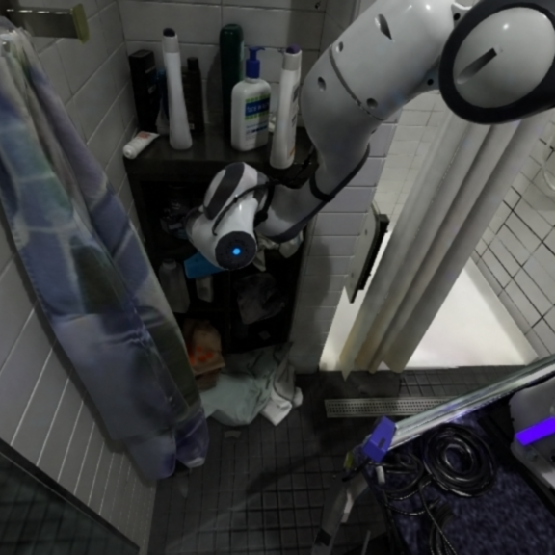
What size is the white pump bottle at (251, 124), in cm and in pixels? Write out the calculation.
True size ≈ 14.0 cm
Opposite edges: (251, 84), (251, 150)
Size in pixels = 150 - 84 = 66 px
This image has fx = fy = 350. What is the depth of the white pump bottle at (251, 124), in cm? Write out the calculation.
Distance = focal length · true size / size in pixels = 350 · 14.0 / 66 = 74.2 cm
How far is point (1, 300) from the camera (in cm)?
38.1
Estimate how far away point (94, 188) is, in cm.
34.7
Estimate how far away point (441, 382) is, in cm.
146.6
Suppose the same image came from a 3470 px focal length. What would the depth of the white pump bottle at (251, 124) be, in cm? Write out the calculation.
Distance = focal length · true size / size in pixels = 3470 · 14.0 / 66 = 736.1 cm
